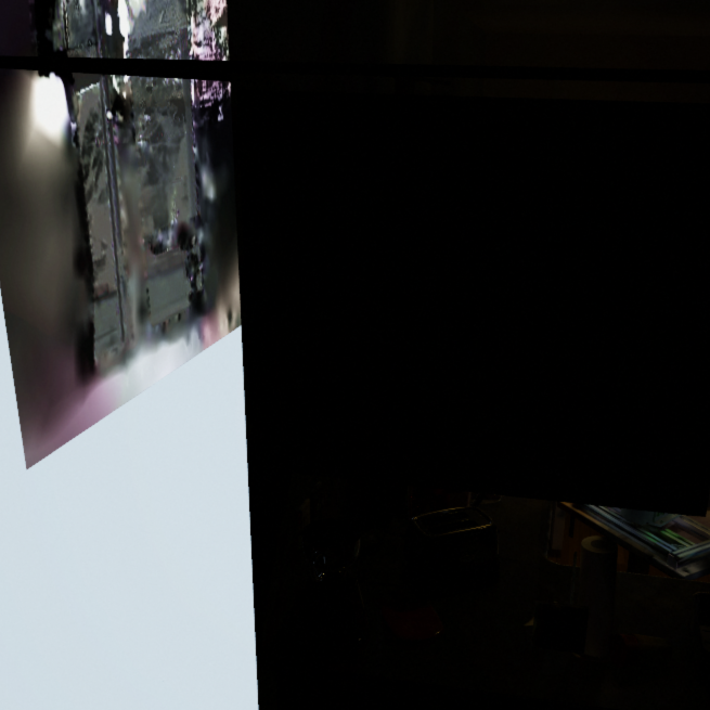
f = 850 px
How much more depth does the paper towel roll at (592, 569) have than point (652, 476)?
(a) 0.5 metres
(b) 0.3 metres
(c) 0.9 metres
(b) 0.3 metres
How much more depth does the toaster at (431, 560) have than point (456, 169)?
(a) 0.4 metres
(b) 0.1 metres
(c) 0.6 metres
(d) 0.2 metres
(c) 0.6 metres
How much more depth does point (411, 575) have than point (312, 253)?
(a) 0.1 metres
(b) 0.2 metres
(c) 0.6 metres
(d) 0.4 metres
(c) 0.6 metres
The blender jug at (330, 537) — depth?
(a) 3.6 metres
(b) 2.0 metres
(b) 2.0 metres
Give the depth of point (617, 130) relative to the camera.
(a) 0.8 metres
(b) 1.5 metres
(b) 1.5 metres
